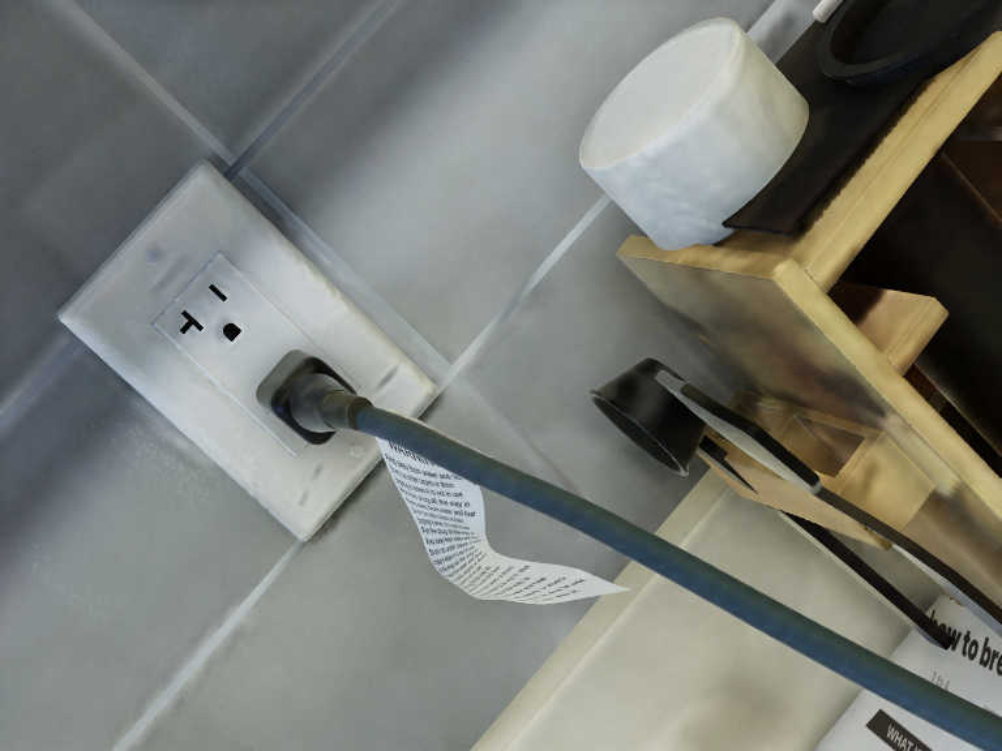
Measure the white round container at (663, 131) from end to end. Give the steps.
Real size ≈ 6.5 cm
Endpoints: (622, 209), (773, 64)
Size in pixels = √((773 − 622)² + (209 − 64)²) = 209 px
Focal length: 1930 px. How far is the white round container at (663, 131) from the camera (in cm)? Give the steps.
Depth = focal length × real size / size in pixels = 1930 × 6.5 / 209 = 60.0 cm
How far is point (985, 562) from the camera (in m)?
0.64
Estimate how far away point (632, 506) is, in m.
0.70
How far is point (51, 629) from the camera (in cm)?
63.8
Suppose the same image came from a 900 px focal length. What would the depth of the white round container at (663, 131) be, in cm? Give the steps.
Depth = focal length × real size / size in pixels = 900 × 6.5 / 209 = 28.0 cm
